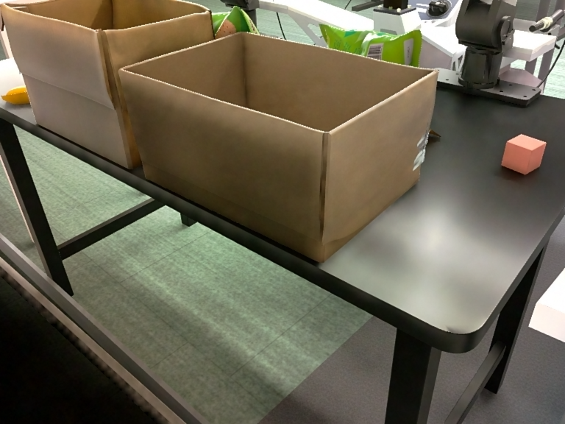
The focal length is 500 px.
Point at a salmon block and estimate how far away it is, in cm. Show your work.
Location: (524, 159)
Endpoints: (505, 148), (541, 160)
Span in pixels = √((541 − 505)² + (160 − 148)²) = 38 px
Actual span ≈ 4.9 cm
Distance from the camera = focal length × actual span ÷ span in pixels = 500 × 4.9 ÷ 38 = 64.5 cm
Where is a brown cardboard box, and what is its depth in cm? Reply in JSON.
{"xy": [286, 156], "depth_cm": 45.9}
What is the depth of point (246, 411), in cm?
110.0
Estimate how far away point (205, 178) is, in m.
0.562
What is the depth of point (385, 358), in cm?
120.3
